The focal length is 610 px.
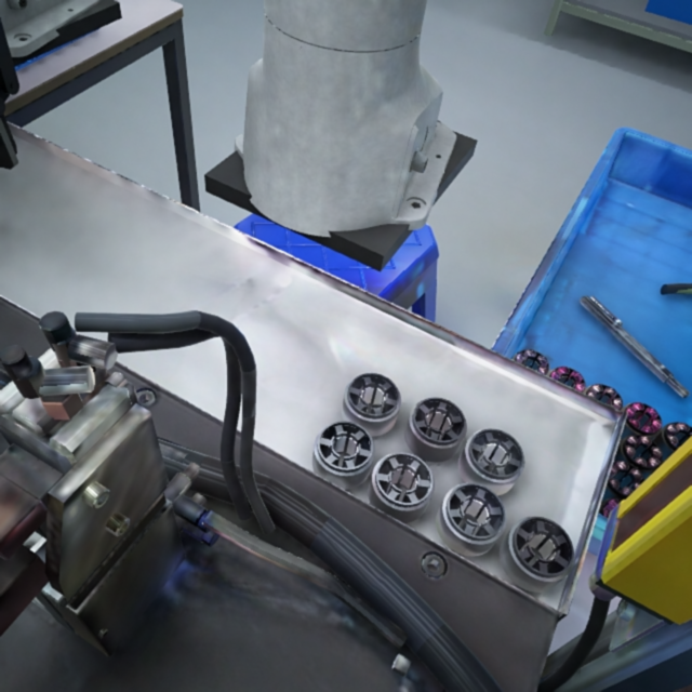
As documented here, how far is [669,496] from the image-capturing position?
178 mm

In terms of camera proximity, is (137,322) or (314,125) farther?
(314,125)

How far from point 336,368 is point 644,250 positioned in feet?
1.625

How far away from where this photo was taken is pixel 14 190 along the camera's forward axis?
19.50 inches

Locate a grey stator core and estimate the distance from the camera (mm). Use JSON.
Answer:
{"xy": [452, 516], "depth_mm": 332}

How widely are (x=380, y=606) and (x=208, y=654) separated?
8.3 centimetres

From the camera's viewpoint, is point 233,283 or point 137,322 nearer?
point 137,322

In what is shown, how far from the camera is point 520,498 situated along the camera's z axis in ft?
1.204

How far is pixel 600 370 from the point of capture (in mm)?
599

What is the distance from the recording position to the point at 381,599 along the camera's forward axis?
28.8cm

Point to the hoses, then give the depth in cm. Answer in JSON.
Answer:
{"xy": [245, 353], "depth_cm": 22.5}

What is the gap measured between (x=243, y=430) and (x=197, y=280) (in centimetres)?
20.9

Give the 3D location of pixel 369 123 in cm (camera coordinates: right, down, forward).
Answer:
(1.6, -15.7, 43.1)

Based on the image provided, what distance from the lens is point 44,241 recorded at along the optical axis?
0.462 metres

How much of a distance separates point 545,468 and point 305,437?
0.497ft

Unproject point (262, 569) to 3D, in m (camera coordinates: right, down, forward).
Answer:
(-0.043, 0.113, 0.310)

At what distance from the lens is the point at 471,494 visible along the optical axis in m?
0.351

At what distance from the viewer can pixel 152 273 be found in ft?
1.488

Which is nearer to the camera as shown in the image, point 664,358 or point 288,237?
point 664,358
